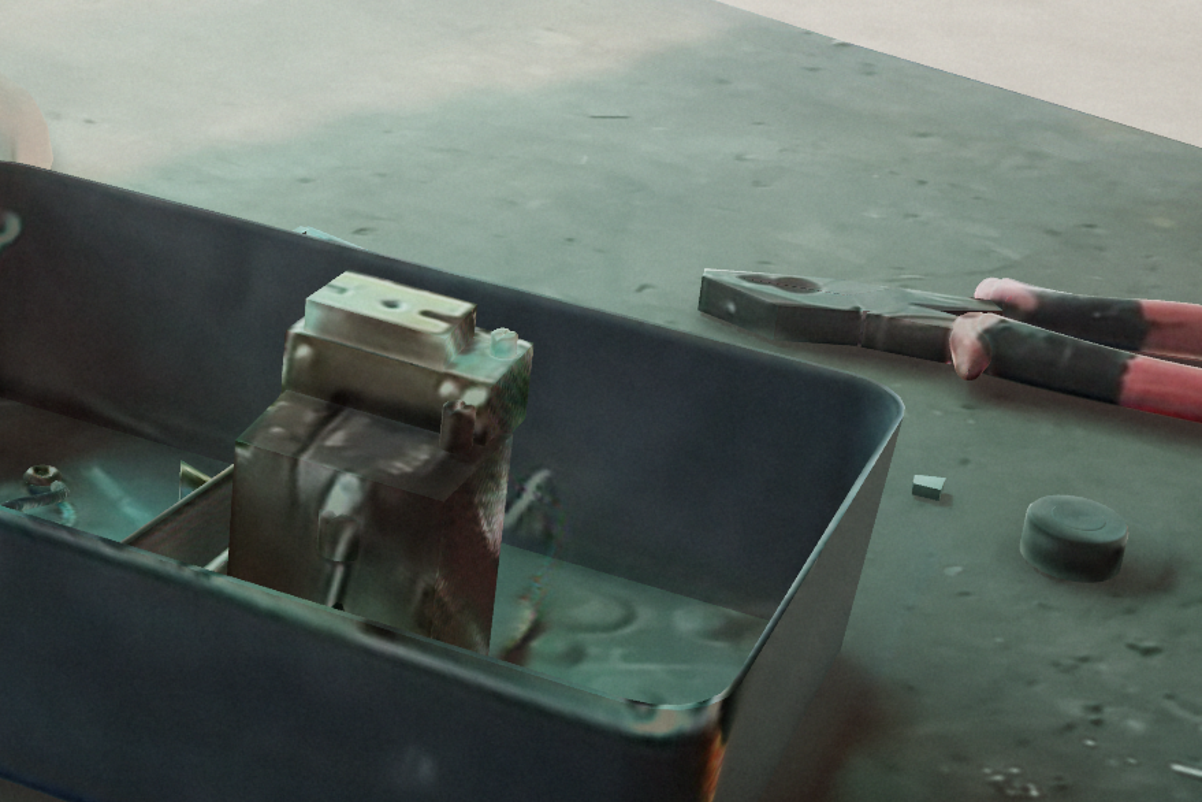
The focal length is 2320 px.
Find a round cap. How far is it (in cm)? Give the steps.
Position in the image: (1056, 528)
Edges: (1023, 527), (1125, 549)
Apparent size = sqrt((1125 - 1023)^2 + (549 - 527)^2) = 104 px
Real size: about 2.3 cm
Depth = focal length * real size / apparent size = 2320 * 2.3 / 104 = 51.3 cm
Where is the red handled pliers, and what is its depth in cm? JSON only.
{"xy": [1003, 311], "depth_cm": 64.2}
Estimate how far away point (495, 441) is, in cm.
41.8
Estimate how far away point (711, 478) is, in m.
0.486
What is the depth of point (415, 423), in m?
0.420
